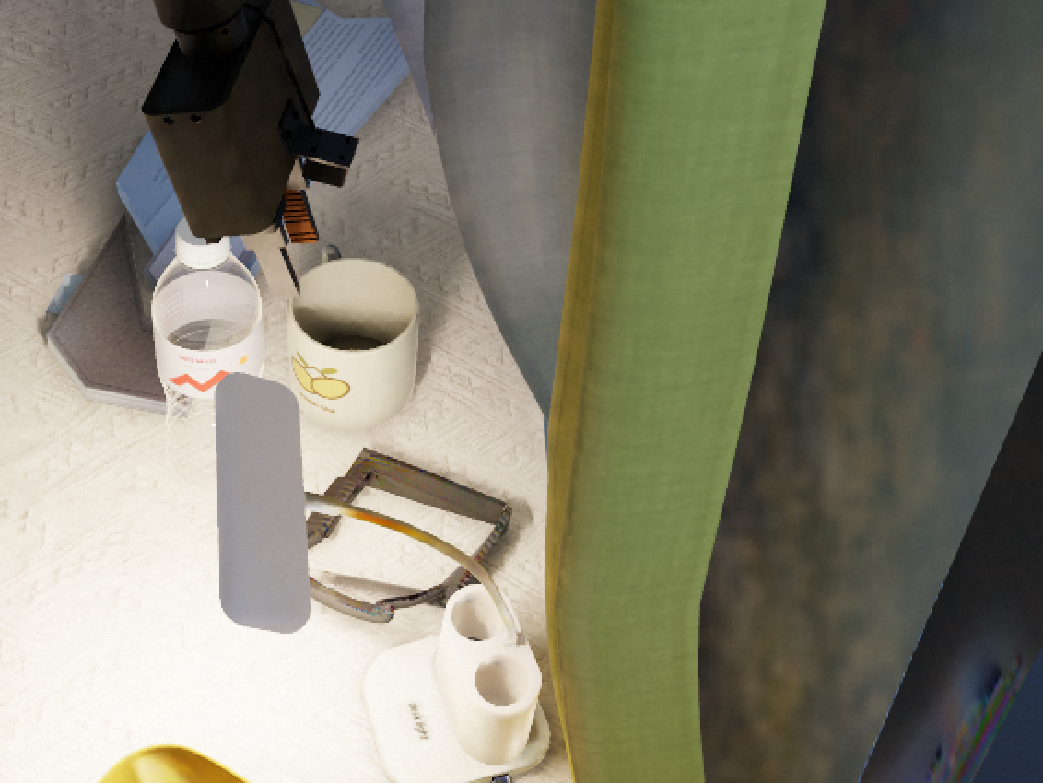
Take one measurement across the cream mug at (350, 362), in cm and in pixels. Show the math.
Real size: about 11.8 cm
Edges: (347, 429), (356, 258)
Apparent size = sqrt((356 - 347)^2 + (429 - 258)^2) = 171 px
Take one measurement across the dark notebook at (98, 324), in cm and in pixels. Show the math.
Real size: about 6.7 cm
Edges: (48, 337), (145, 313)
Apparent size = sqrt((145 - 48)^2 + (337 - 313)^2) = 100 px
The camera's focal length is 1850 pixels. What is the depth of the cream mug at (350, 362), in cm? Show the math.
Distance = focal length * real size / apparent size = 1850 * 11.8 / 171 = 127.7 cm
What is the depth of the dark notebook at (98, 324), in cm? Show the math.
Distance = focal length * real size / apparent size = 1850 * 6.7 / 100 = 124.0 cm
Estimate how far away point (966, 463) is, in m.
0.786
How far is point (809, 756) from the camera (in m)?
1.032
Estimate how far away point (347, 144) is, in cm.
104.6
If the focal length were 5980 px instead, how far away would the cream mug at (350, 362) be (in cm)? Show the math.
Distance = focal length * real size / apparent size = 5980 * 11.8 / 171 = 412.7 cm
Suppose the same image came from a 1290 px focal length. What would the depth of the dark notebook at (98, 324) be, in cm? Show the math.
Distance = focal length * real size / apparent size = 1290 * 6.7 / 100 = 86.4 cm
